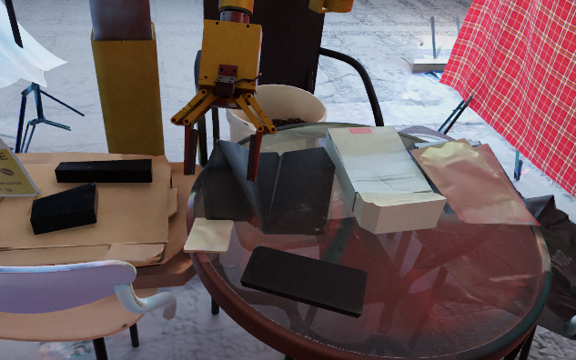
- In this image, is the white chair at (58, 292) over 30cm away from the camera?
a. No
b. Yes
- b
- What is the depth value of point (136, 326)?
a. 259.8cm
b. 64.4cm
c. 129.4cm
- c
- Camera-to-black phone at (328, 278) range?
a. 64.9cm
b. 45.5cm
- a
